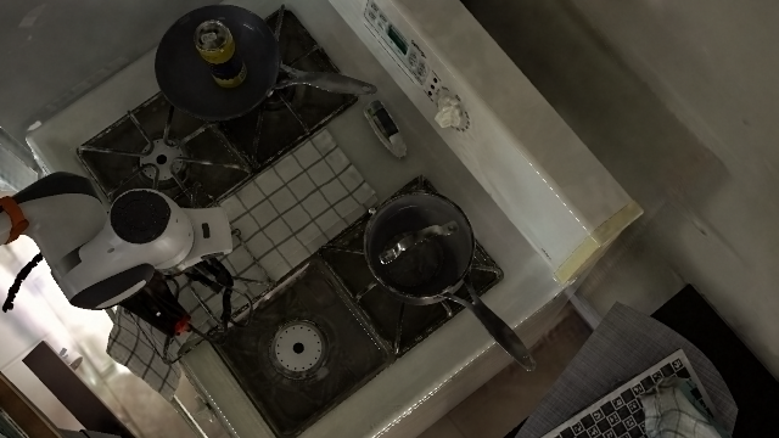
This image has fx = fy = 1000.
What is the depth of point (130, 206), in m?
1.20
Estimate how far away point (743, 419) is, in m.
1.70
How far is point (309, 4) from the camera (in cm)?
174.4
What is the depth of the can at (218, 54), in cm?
155.6
